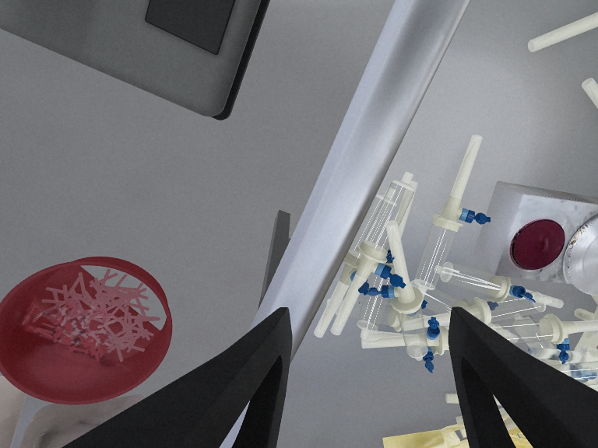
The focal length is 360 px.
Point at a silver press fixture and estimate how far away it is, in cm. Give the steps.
Location: (564, 232)
Edges: (560, 283), (578, 194)
Span in the image = sqrt((578 - 560)^2 + (283 - 194)^2) = 91 px
Real span: about 5.4 cm
Distance = focal length * real span / span in the image = 360 * 5.4 / 91 = 21.4 cm
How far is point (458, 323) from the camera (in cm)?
10.3
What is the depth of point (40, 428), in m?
1.073
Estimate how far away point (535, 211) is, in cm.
19.4
